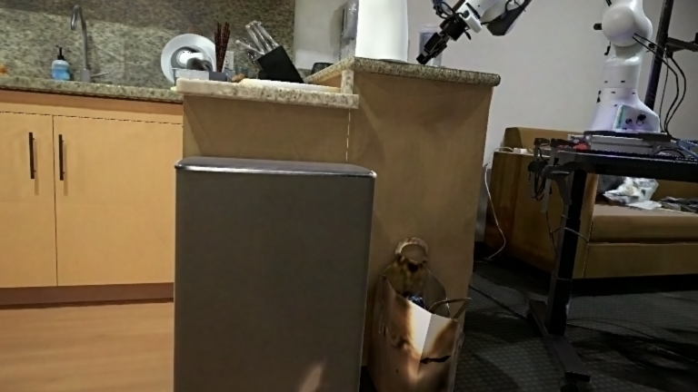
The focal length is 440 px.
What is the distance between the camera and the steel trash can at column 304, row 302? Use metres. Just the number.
1.06
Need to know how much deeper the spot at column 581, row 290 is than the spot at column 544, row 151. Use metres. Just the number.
0.77
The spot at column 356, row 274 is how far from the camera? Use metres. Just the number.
1.08
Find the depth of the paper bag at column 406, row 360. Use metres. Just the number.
1.18
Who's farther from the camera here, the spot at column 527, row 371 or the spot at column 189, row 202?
spot at column 527, row 371
